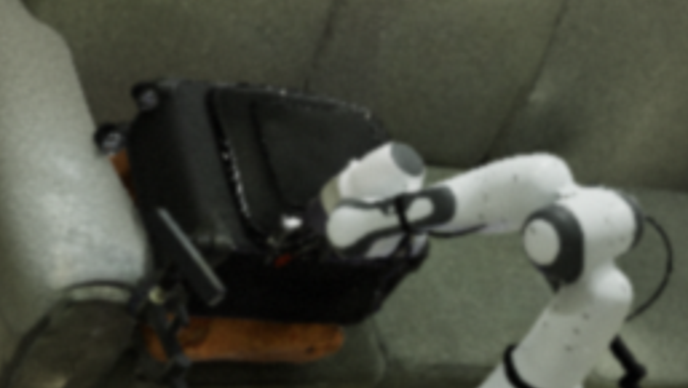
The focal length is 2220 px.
(1) camera to point column 22, row 202 distance pls
Solution: 3.87 m.
(2) Estimate how far point column 108, row 271 lies from point column 22, row 202 in the physical scene.
Solution: 0.20 m.
(3) Where along the depth axis is point column 108, row 271, counting from the camera?
Solution: 3.85 m.
(4) What's the depth to point column 255, row 260?
Solution: 3.86 m.
(5) Which of point column 574, row 287 and point column 169, row 103 is the camera farther from?
Solution: Point column 169, row 103.
(6) How far away from the viewer does point column 582, row 351 sit?
Solution: 3.34 m.
